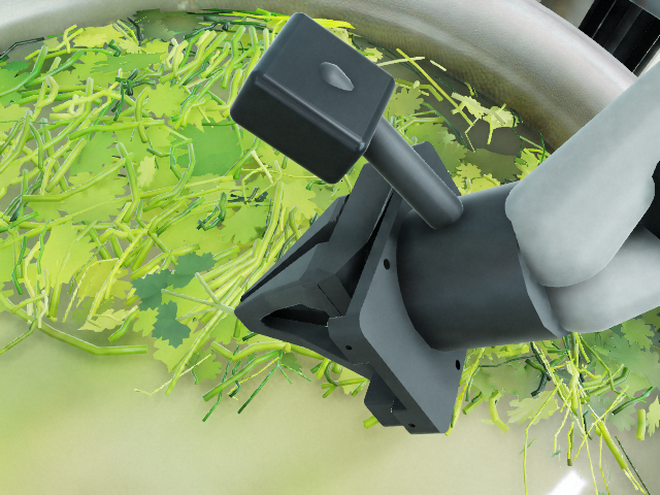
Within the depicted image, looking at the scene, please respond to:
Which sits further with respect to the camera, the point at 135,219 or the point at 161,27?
the point at 161,27

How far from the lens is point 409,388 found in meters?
0.243

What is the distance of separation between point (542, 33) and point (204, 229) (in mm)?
273

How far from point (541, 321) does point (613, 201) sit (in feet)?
0.145

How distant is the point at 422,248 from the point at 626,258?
0.067 m

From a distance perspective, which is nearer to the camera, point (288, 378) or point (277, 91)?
point (277, 91)

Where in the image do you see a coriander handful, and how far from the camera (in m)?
[61, 255], 0.414 m

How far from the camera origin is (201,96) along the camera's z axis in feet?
1.592

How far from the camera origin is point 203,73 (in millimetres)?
494

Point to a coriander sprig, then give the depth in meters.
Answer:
(189, 266), 0.347 meters

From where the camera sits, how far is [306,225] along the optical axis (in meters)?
0.452

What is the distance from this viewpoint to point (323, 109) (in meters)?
0.212

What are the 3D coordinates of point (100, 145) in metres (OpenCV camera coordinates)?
(-0.148, -0.066, 0.456)

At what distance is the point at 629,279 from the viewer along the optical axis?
0.756 feet

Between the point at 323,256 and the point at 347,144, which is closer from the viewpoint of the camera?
the point at 347,144

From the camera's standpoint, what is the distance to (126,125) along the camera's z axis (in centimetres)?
46.3

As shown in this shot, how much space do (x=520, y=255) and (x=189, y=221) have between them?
25.9 centimetres

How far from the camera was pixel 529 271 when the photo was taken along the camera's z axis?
0.230m

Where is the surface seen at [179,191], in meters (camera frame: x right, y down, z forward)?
(-0.094, -0.035, 0.445)

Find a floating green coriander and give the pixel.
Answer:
(11, 88)
